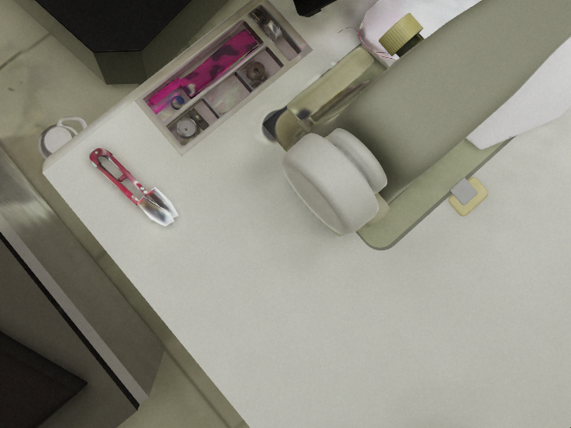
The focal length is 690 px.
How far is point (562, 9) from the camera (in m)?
0.539
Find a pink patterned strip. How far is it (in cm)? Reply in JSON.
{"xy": [220, 66], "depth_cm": 75.0}
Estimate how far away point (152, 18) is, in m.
1.291
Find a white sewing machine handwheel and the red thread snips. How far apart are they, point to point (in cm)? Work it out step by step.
White sewing machine handwheel: at (342, 198), depth ≈ 50.8 cm
Red thread snips: at (155, 212), depth ≈ 70.4 cm
Gap in the image plane ≈ 16.2 cm
Depth gap = 70.4 − 50.8 = 19.6 cm
Distance = √(gap in the image plane² + depth gap²) = √(16.2² + 19.6²) = 25.4 cm
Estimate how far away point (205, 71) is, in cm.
74.9
